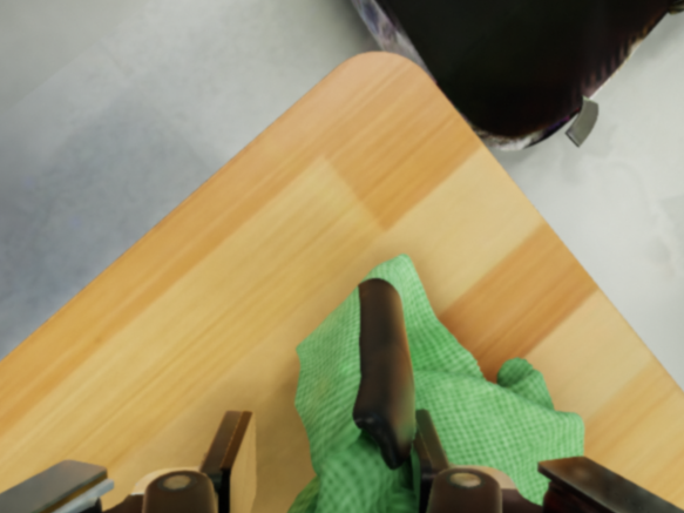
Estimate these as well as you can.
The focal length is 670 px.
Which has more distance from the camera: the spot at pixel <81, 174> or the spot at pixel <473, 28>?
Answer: The more distant is the spot at pixel <81, 174>.
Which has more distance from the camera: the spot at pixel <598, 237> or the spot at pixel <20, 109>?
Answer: The more distant is the spot at pixel <598, 237>.
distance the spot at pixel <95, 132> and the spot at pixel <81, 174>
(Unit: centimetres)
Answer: Approximately 4.9 centimeters.
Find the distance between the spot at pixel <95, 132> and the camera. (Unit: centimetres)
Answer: Maybe 72.7 centimeters.
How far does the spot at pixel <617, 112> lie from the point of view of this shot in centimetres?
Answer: Approximately 81.5 centimeters.
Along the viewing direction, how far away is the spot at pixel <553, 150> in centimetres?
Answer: About 80.8 centimeters.
